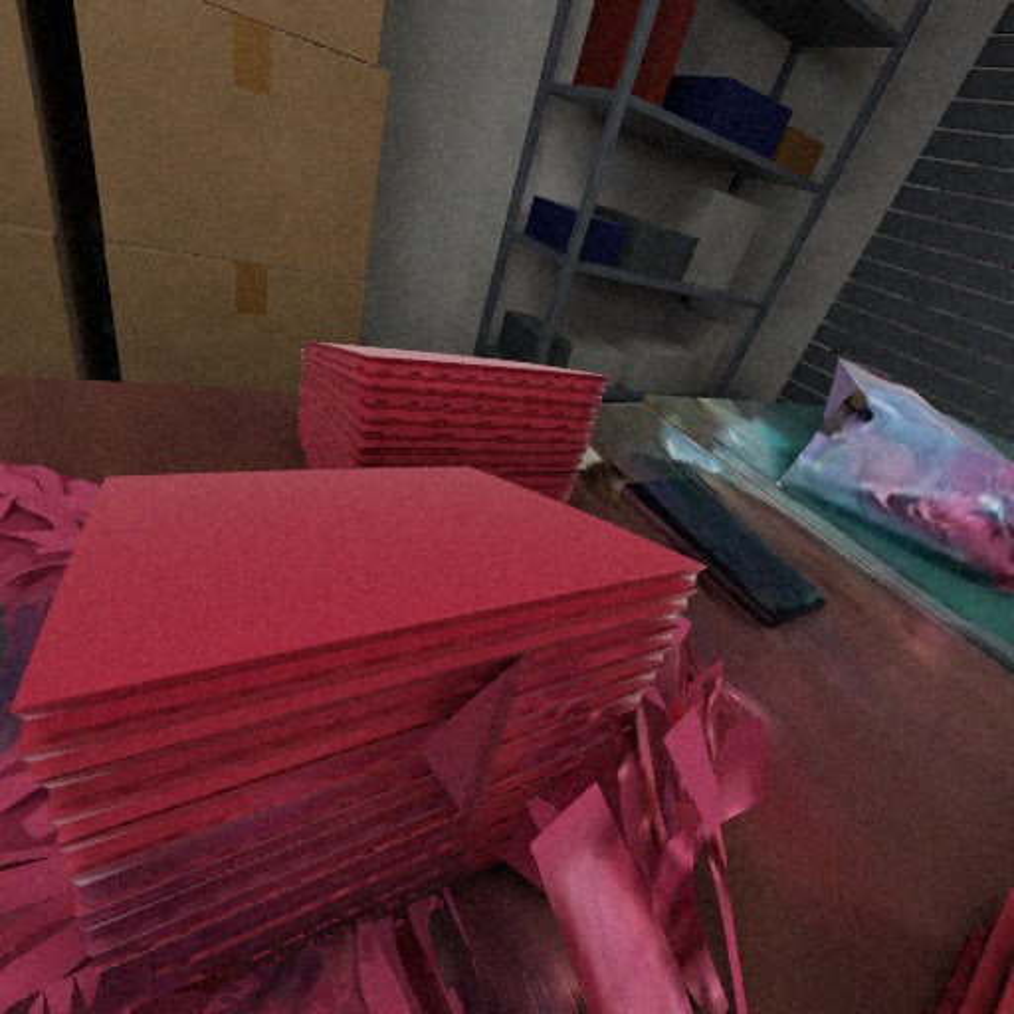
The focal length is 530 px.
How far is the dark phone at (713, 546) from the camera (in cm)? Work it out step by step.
Actual size ≈ 15.7 cm
Edge pixels: (634, 483), (802, 617)
Size in the image = √((802 − 634)² + (617 − 483)²) = 215 px
Depth = focal length × actual size / size in the image = 530 × 15.7 / 215 = 38.7 cm
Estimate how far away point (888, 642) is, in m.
0.366
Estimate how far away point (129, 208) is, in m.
0.977
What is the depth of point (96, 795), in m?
0.085
